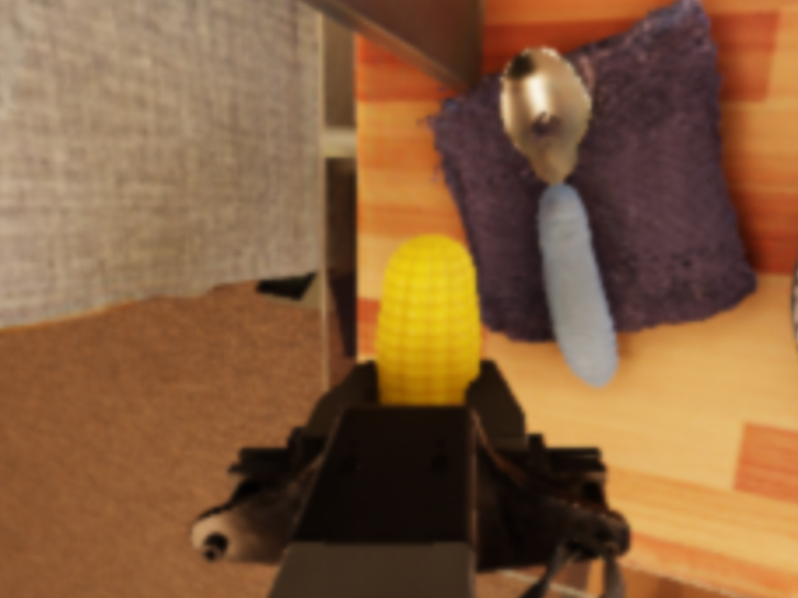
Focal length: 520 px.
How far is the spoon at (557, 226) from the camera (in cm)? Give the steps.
Actual span ≈ 12.1 cm
Edges: (538, 48), (574, 373)
Span in pixels = √((574 − 538)² + (373 − 48)²) = 327 px
Depth = focal length × actual span ÷ span in pixels = 520 × 12.1 ÷ 327 = 19.2 cm
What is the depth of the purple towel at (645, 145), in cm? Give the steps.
Actual span ≈ 10.3 cm
Edges: (627, 32), (675, 324)
Span in pixels = √((675 − 627)² + (324 − 32)²) = 296 px
Depth = focal length × actual span ÷ span in pixels = 520 × 10.3 ÷ 296 = 18.1 cm
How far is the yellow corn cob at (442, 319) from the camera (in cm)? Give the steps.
Actual span ≈ 3.0 cm
Edges: (378, 319), (479, 319)
Span in pixels = 479 − 378 = 101 px
Depth = focal length × actual span ÷ span in pixels = 520 × 3.0 ÷ 101 = 15.4 cm
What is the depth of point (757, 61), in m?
0.18
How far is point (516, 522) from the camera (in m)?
0.12
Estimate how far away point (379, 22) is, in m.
0.13
